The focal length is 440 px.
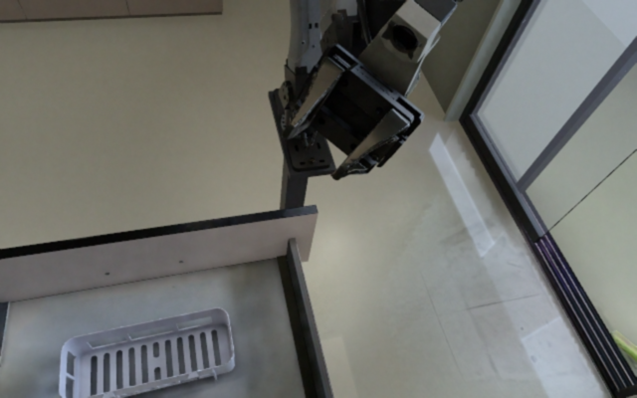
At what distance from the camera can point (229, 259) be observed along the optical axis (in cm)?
85.3

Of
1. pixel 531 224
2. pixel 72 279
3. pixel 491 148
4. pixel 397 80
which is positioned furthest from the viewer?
pixel 491 148

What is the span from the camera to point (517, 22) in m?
1.660

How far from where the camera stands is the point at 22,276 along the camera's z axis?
0.728m

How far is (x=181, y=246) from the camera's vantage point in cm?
77.0

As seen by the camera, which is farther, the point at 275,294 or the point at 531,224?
the point at 531,224

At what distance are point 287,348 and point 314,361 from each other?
7.3 centimetres

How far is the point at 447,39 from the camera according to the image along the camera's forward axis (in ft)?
6.683

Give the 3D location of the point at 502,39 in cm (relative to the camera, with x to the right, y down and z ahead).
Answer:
(72.7, -63.3, 174.6)

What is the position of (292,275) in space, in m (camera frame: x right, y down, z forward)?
(-0.051, 0.147, 0.851)

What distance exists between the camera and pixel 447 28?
2025mm

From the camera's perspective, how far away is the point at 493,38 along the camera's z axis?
173.8 centimetres

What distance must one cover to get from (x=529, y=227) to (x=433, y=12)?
5.390ft

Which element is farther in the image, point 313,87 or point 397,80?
point 397,80

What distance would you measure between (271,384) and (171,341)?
0.622 feet

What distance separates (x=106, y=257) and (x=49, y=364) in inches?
7.93

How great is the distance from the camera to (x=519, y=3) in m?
1.625
